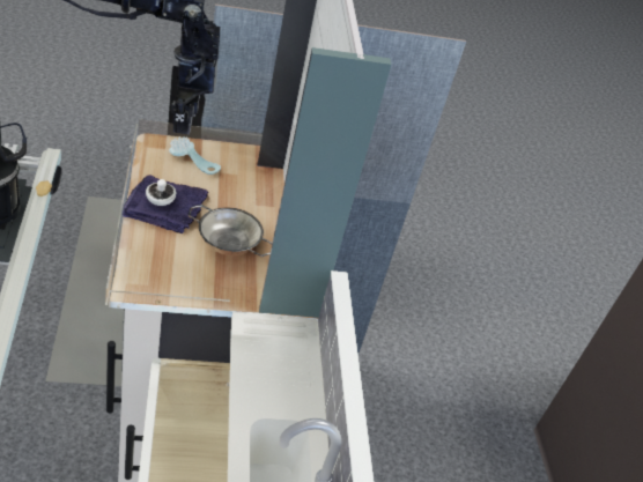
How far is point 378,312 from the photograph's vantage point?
200.9cm

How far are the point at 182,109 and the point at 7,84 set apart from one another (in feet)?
5.368

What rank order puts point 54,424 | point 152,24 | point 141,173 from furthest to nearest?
point 152,24 → point 54,424 → point 141,173

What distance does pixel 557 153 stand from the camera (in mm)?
2732

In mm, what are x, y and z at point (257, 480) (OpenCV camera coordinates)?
(-83, 310, 1032)

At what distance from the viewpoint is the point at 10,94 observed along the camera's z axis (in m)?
2.390

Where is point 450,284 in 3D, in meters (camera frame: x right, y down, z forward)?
(0.344, 0.117, 2.136)

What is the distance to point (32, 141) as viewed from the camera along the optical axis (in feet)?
7.369

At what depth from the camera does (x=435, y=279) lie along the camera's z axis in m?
2.142

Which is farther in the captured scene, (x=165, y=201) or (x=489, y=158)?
(x=489, y=158)

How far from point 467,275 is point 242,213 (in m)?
1.094

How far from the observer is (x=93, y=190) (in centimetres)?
214.4

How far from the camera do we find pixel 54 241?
197.8cm

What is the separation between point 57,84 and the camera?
247.0 centimetres

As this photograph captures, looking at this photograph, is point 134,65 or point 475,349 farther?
point 134,65

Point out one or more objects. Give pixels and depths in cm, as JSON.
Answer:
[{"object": "pale teal brush", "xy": [178, 146], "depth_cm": 134.1}, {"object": "black bar handle", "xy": [110, 349], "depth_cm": 118.6}, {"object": "silver metal pan", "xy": [246, 231], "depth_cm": 122.4}, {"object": "white kitchen cabinet", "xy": [145, 473], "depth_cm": 103.1}]

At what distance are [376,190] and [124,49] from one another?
150.6 centimetres

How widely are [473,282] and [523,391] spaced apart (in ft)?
1.181
